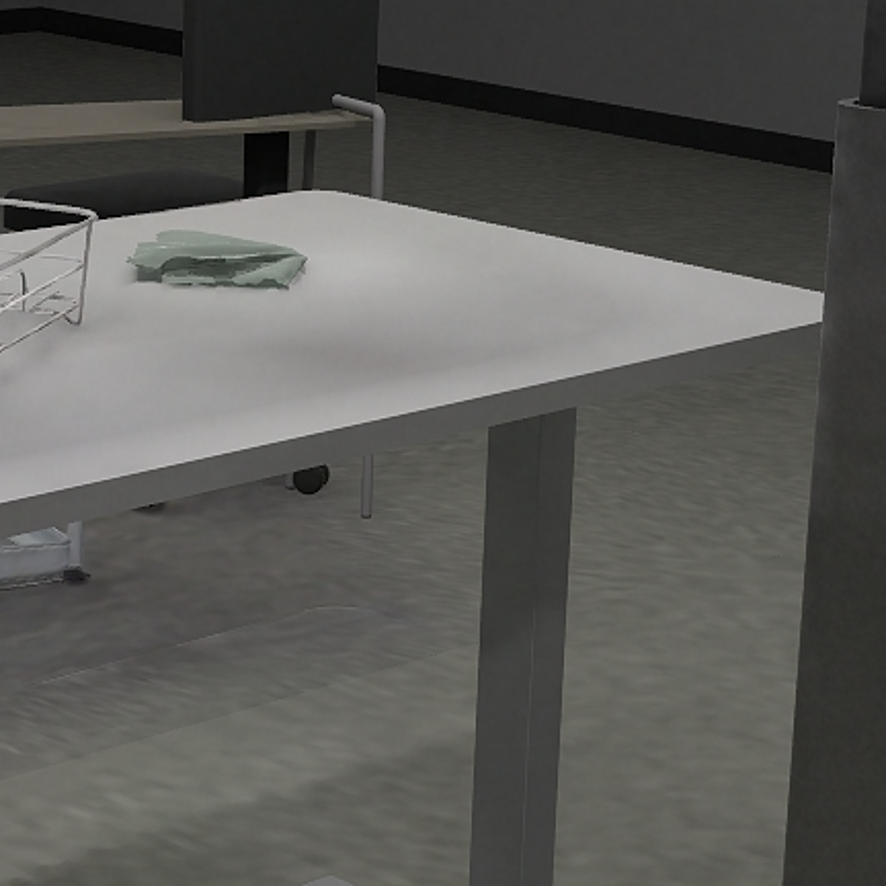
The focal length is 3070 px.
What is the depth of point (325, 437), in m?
2.18
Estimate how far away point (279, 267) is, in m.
2.65
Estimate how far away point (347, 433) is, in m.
2.19
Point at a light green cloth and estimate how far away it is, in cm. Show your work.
Location: (212, 265)
Edge pixels: (135, 252), (303, 266)
Size in the image = √((303 - 135)² + (266 - 252)²) = 169 px
Physical size ≈ 14.7 cm
Depth = focal length · physical size / size in the image = 3070 · 14.7 / 169 = 267.0 cm
